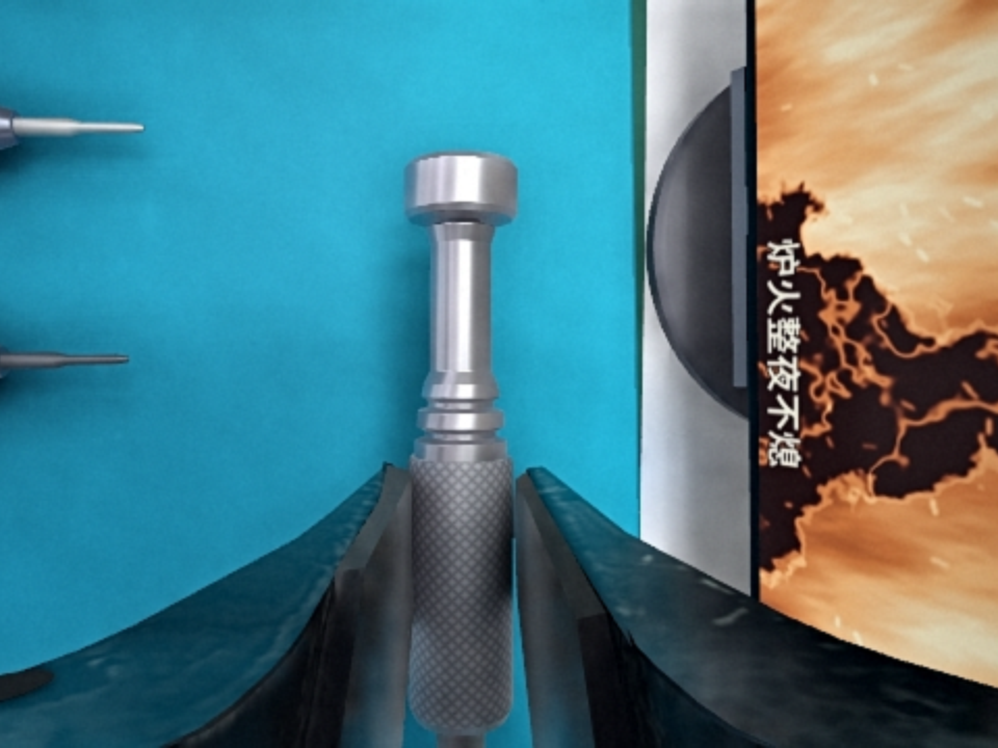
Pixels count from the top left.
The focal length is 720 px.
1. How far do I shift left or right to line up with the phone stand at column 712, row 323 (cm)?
4.8 cm to the right
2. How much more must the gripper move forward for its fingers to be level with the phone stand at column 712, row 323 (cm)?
3.7 cm
